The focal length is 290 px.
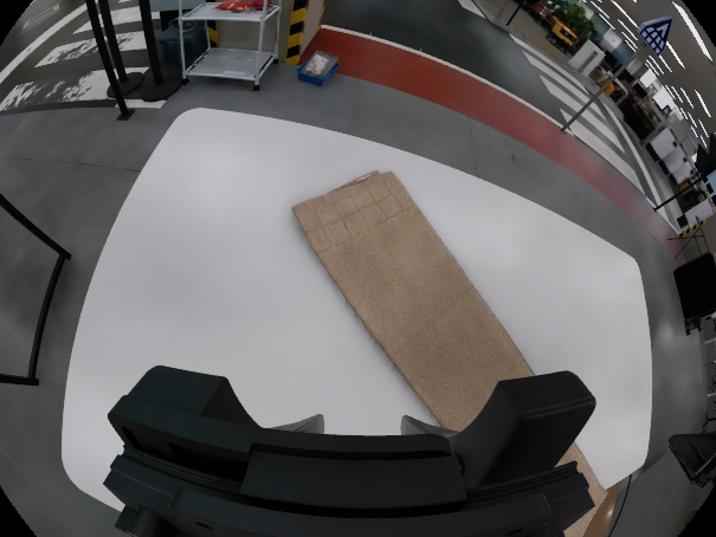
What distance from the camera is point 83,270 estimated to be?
890 millimetres

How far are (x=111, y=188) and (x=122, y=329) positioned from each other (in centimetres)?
134.2

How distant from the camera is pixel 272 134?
39.6 cm

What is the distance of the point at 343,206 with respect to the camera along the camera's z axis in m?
0.367

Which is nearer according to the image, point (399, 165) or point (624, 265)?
point (399, 165)

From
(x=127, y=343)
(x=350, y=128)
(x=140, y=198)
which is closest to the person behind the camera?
(x=127, y=343)

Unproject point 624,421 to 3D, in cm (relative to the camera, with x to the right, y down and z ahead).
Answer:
(59.4, 34.4, 38.2)

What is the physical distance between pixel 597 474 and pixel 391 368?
52.5cm

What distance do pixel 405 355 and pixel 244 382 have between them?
181 millimetres

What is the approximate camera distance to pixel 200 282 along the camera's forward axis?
0.982ft

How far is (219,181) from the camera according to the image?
34.8 cm

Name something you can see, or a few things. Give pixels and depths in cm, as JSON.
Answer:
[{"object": "rack", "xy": [236, 70], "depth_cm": 141.3}, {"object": "post", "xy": [149, 28], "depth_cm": 90.7}, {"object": "long tan towel", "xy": [476, 354], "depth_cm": 34.3}]

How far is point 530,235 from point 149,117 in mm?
1934

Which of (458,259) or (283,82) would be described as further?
(283,82)

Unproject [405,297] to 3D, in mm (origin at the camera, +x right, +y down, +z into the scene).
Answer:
(57, 35, 346)

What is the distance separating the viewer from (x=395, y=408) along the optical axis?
30.4 cm

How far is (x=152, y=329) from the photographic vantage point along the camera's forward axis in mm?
265

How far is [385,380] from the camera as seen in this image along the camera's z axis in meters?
0.314
